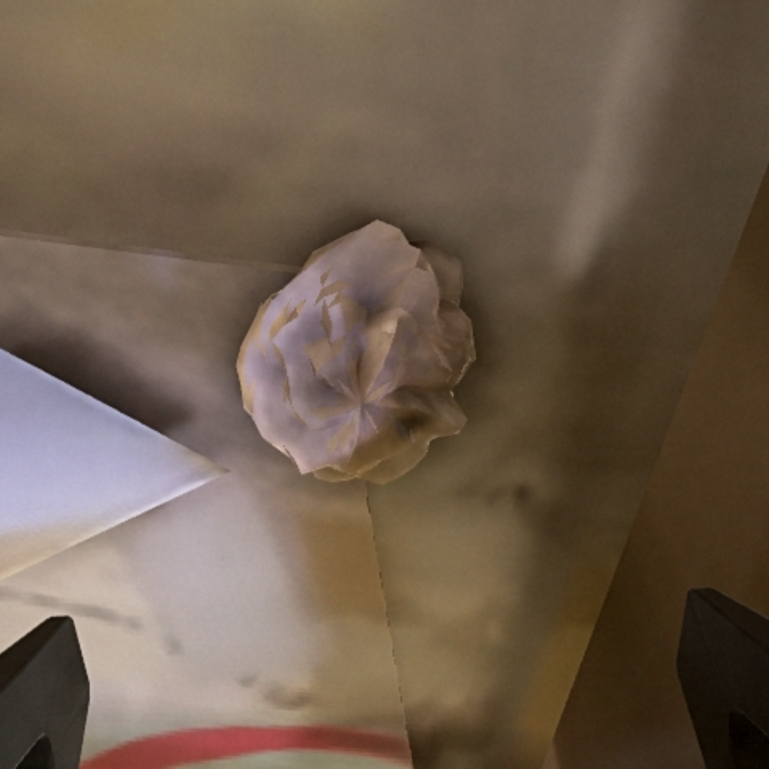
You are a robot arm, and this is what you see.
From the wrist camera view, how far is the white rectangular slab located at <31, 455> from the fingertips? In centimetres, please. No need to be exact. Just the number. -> 10
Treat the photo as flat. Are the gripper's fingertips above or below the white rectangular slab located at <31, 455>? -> below
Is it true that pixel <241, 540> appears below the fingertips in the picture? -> no
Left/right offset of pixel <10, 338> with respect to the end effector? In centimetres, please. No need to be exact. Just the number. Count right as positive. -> -8
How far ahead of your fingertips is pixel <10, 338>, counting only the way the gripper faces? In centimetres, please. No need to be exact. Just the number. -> 9
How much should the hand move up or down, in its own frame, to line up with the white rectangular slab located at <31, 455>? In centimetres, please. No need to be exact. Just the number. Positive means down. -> 2
